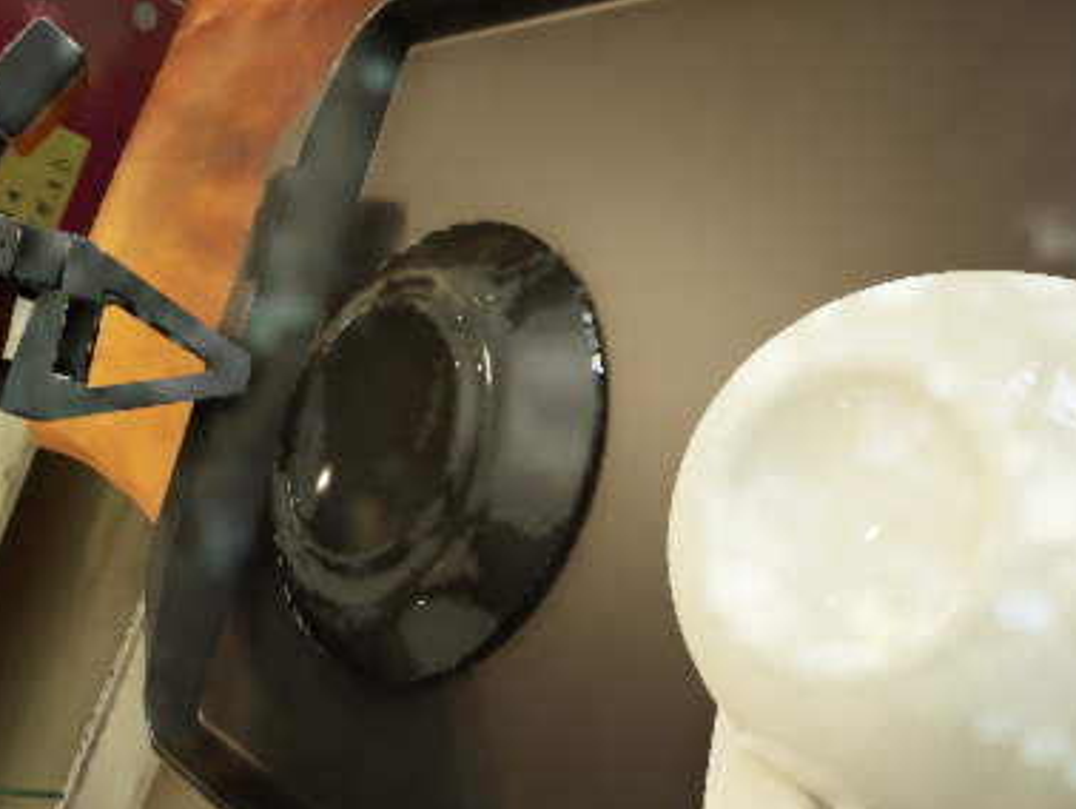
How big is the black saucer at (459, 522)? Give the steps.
Actual size ≈ 14.9 cm
Edge pixels: (331, 660), (541, 239)
Size in pixels = √((541 - 331)² + (660 - 239)²) = 470 px
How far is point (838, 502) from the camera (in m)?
0.158
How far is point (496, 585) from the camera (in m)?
0.302
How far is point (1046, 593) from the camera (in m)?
0.135
